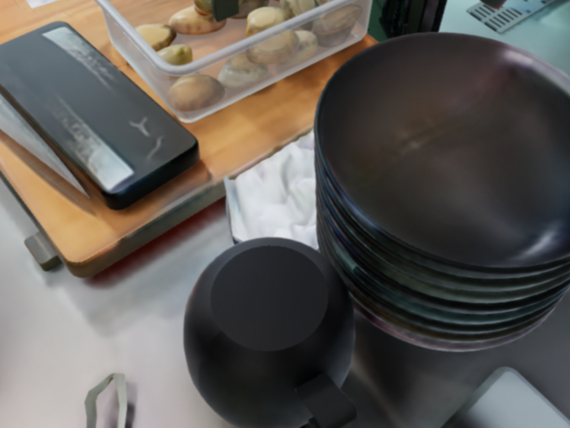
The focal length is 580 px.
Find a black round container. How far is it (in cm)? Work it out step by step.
Pixel: (252, 336)
Endpoints: (183, 336), (355, 330)
Apparent size = √((355 − 183)² + (336 − 330)²) = 172 px
Physical size ≈ 10.6 cm
Distance = focal length × physical size / apparent size = 580 × 10.6 / 172 = 35.7 cm
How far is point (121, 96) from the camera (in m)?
0.528
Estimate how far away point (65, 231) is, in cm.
47.1
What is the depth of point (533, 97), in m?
0.443
